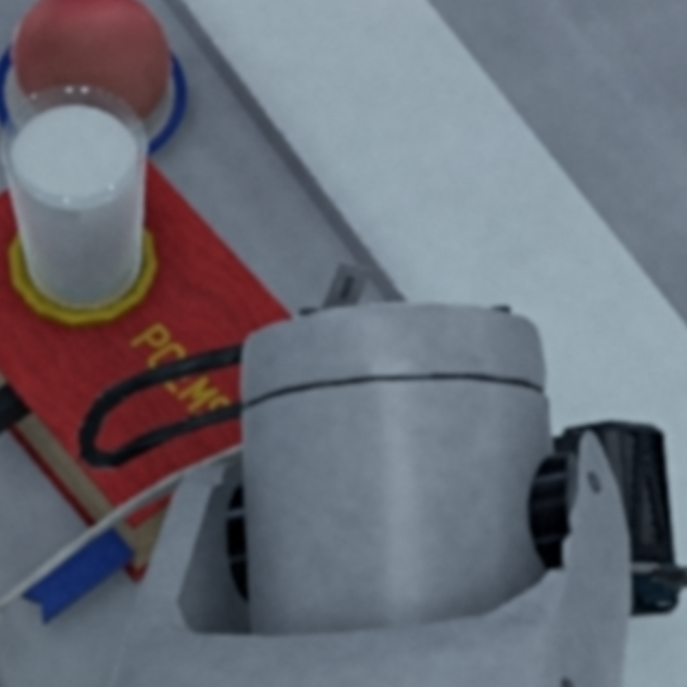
### Which is the more faraway one, pixel x=120, y=488 or pixel x=558, y=81?
pixel x=558, y=81

### Taking depth into account, what's the distance between pixel x=369, y=623 and pixel x=187, y=267 (millimetres)? Just the number.
385

### How far is pixel x=126, y=170 from where the picture was taken (millimetres)? Just the number.
636

### How far are pixel x=558, y=81 and pixel x=126, y=170 from each other (millimetres)? Just the number.
1270

### Of pixel x=369, y=623 and pixel x=187, y=267, which has the smaller depth?
pixel x=369, y=623

